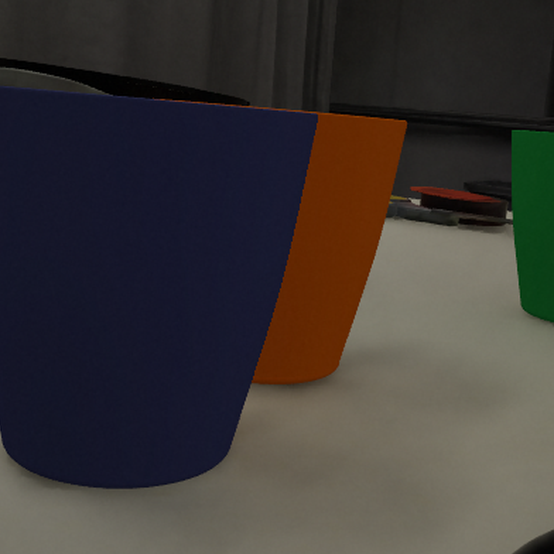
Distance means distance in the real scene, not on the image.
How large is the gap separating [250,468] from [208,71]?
1818mm

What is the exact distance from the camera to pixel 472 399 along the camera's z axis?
26.3cm

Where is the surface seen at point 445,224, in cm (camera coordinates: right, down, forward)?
(13.2, -4.2, 68.7)

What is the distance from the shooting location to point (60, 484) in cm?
18.3

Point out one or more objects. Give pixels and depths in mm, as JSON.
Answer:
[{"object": "blue cup", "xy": [161, 236], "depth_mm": 161}]

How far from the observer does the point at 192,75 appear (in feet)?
6.265

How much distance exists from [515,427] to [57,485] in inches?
4.94

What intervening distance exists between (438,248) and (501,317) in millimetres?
192

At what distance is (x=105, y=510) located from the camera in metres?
0.173

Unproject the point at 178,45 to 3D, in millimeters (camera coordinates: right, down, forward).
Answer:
(-212, -500, 1874)

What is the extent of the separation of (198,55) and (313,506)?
1814 millimetres

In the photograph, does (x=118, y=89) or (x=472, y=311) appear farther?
(x=472, y=311)

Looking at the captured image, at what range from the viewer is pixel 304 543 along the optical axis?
6.60 inches

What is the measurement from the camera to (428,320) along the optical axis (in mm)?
361

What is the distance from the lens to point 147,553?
159 mm

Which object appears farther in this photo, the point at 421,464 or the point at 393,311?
the point at 393,311

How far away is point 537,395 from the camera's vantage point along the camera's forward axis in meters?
0.273

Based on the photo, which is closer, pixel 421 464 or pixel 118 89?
pixel 421 464
